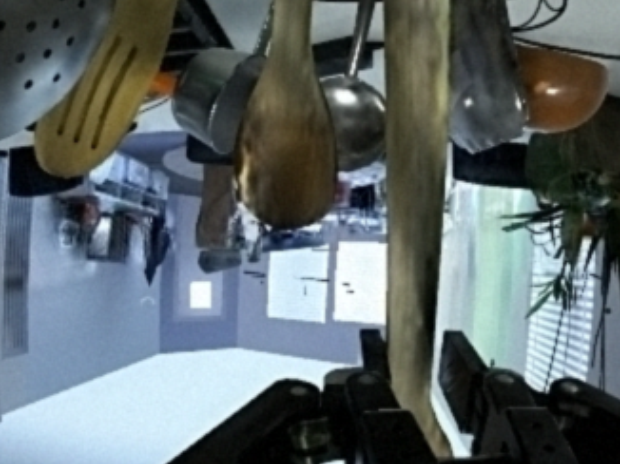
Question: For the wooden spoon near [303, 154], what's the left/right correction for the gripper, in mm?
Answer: Approximately 43 millimeters left.

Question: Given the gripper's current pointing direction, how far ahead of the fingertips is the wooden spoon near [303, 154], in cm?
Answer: Around 11.5 centimeters forward.

